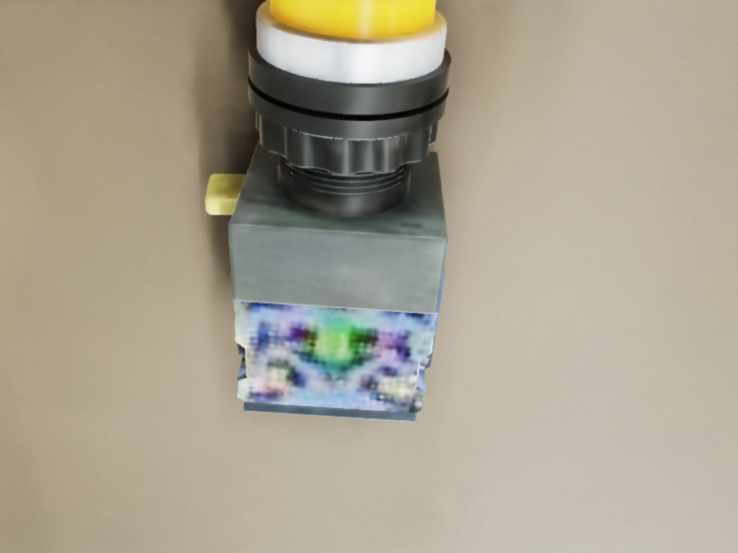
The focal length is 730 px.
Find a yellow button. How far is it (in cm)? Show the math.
Location: (332, 350)
Edge pixels: (205, 206), (444, 211)
Size in the image = sqrt((444 - 205)^2 + (211 - 206)^2) = 239 px
Real size: about 3.7 cm
Depth = focal length * real size / size in the image = 730 * 3.7 / 239 = 11.3 cm
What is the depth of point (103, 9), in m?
0.120
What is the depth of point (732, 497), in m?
0.176
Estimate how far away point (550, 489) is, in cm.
17.6
